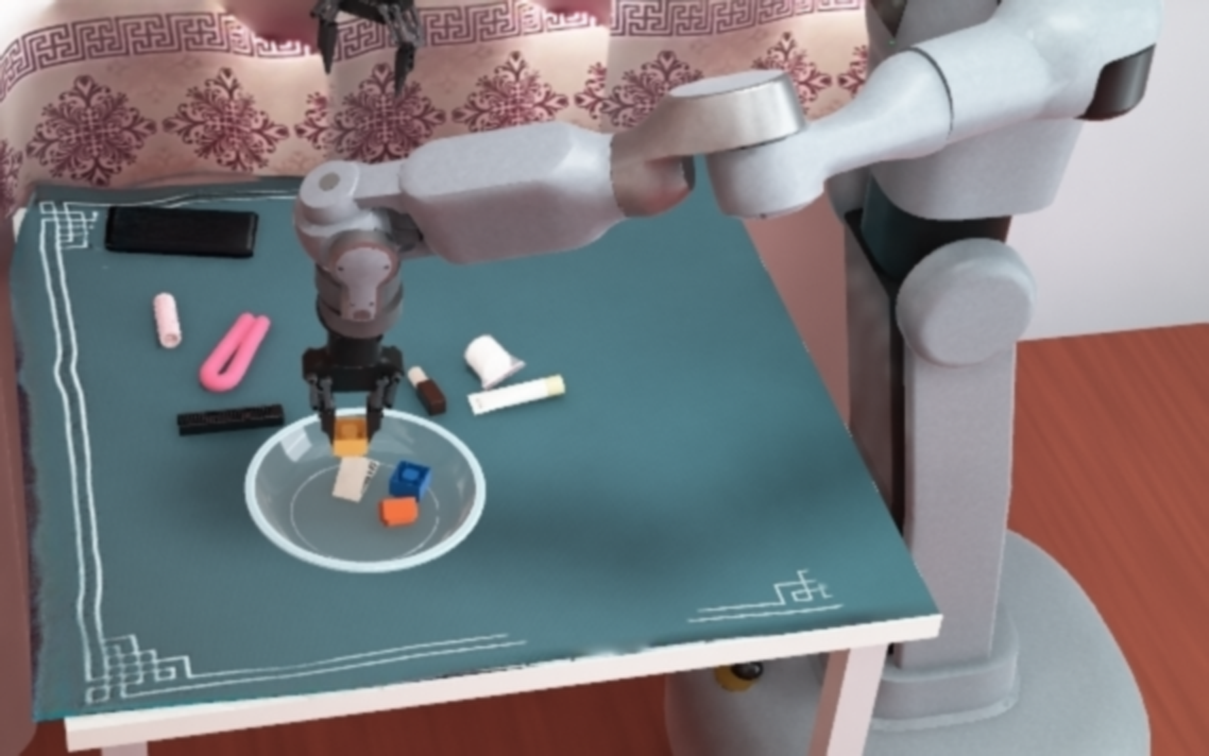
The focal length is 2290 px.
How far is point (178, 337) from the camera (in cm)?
239.0
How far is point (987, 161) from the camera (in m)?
2.21
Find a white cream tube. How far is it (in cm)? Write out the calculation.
Location: (514, 394)
Edge pixels: (470, 405), (545, 387)
Span in pixels = √((545 - 470)² + (405 - 387)²) = 77 px
True span ≈ 8.0 cm
Depth = focal length × true span / span in pixels = 2290 × 8.0 / 77 = 237.9 cm
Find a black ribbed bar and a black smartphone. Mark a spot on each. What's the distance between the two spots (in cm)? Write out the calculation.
Black ribbed bar: pixel (212, 418), depth ≈ 230.7 cm
Black smartphone: pixel (155, 229), depth ≈ 253.7 cm
Gap in the image plane ≈ 23.0 cm
Depth gap = 253.7 - 230.7 = 23.0 cm
Total distance = √(gap in the image plane² + depth gap²) = √(23.0² + 23.0²) = 32.5 cm
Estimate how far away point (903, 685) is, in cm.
266.4
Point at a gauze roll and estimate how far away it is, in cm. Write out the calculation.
Location: (490, 361)
Edge pixels: (479, 338), (505, 377)
Span in pixels = √((505 - 479)² + (377 - 338)²) = 47 px
True span ≈ 5.1 cm
Depth = focal length × true span / span in pixels = 2290 × 5.1 / 47 = 248.5 cm
